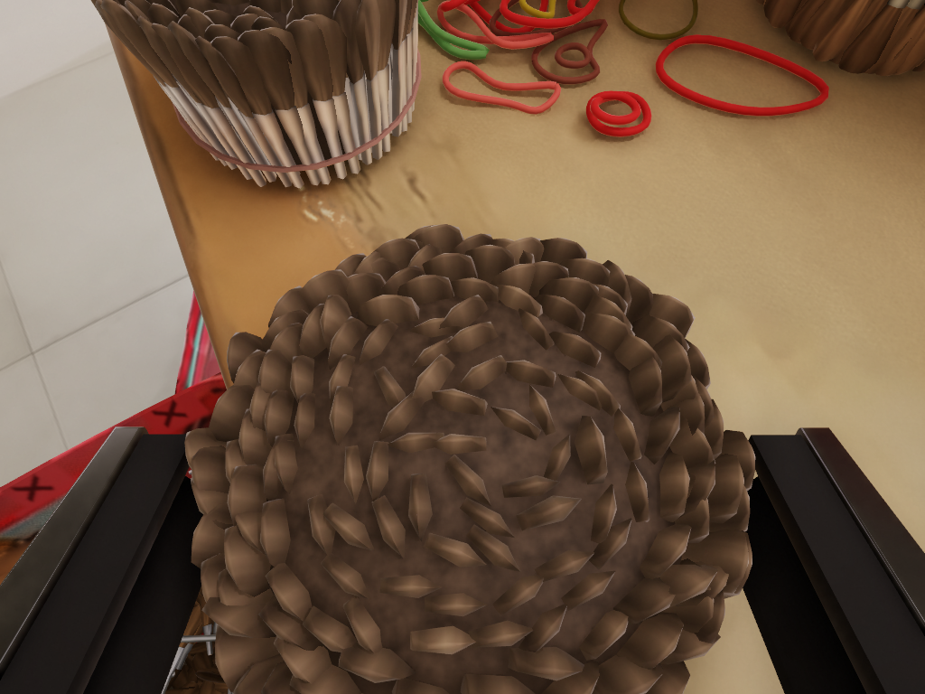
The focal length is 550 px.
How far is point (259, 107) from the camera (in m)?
0.117
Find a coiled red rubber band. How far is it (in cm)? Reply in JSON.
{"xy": [629, 98], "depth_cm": 15.2}
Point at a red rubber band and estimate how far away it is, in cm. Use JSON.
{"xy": [806, 72], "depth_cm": 16.1}
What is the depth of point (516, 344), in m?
0.081
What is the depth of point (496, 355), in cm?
8.0
